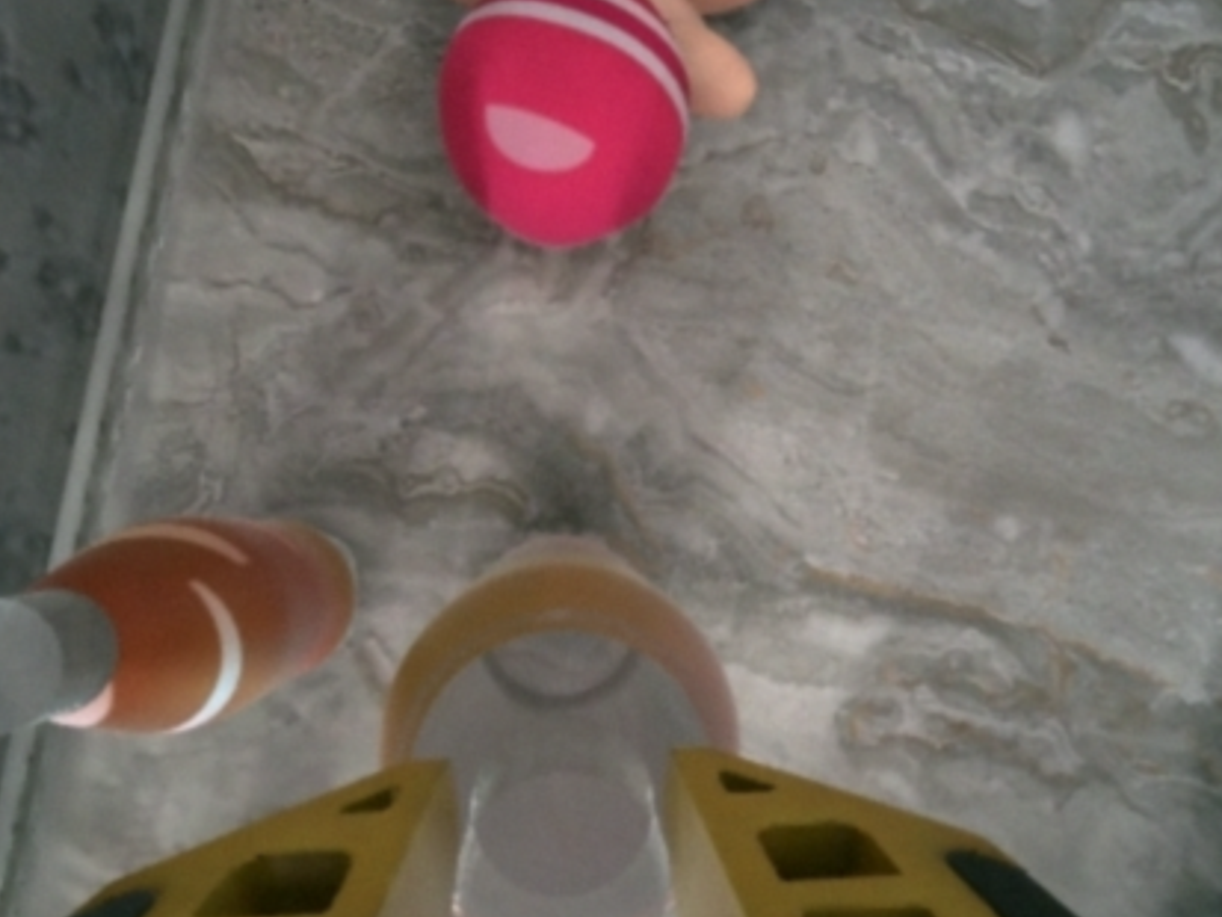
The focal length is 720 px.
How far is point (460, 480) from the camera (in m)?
0.293
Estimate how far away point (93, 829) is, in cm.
28.0
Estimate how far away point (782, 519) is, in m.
0.297
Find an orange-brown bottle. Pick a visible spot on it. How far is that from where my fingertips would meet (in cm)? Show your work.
Where the fingertips would meet: pixel (560, 770), depth ~ 9.7 cm
Orange-brown bottle: pixel (155, 667), depth ~ 15.6 cm
Ahead = object depth - fingertip depth = 15.6 - 9.7 = 5.9 cm
Right of the fingertips ~ -9.1 cm
Down from the fingertips ~ 0.1 cm
Straight-line distance = sqrt(ahead**2 + right**2 + down**2) = sqrt(5.9**2 + (-9.1)**2 + 0.1**2) = 10.8 cm
